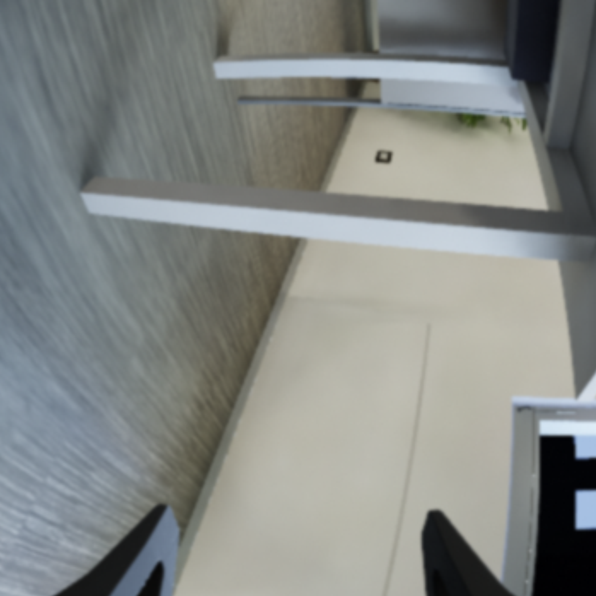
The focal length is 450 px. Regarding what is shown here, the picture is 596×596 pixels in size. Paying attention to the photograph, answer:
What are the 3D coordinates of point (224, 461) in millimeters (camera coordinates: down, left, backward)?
(565, 249, -1472)

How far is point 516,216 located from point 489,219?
41mm

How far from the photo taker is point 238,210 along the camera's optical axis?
2.129 feet

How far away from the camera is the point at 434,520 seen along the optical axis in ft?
0.325

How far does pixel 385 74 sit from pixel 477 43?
0.254m

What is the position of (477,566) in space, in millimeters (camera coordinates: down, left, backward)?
(58, -36, -79)

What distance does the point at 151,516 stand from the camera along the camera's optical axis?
100 millimetres

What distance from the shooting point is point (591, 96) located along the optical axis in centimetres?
50.7

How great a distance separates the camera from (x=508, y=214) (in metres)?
0.556

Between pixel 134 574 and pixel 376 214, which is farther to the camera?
pixel 376 214

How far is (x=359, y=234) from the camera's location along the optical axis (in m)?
0.618

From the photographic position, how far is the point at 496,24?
34.12 inches

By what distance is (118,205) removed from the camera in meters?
0.724

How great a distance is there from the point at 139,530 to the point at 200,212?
2.036 feet

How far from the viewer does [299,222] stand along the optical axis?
63.3 cm

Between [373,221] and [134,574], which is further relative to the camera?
[373,221]

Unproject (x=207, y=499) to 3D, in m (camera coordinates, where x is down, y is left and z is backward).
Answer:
(0.673, 0.296, -1.384)

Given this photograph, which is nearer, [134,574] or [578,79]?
[134,574]

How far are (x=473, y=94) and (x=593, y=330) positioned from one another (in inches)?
31.03

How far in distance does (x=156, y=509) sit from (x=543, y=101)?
93.0 cm

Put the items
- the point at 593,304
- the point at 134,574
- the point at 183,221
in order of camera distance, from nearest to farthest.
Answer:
the point at 134,574
the point at 593,304
the point at 183,221

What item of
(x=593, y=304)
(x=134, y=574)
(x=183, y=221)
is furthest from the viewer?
(x=183, y=221)

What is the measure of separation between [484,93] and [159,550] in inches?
47.59
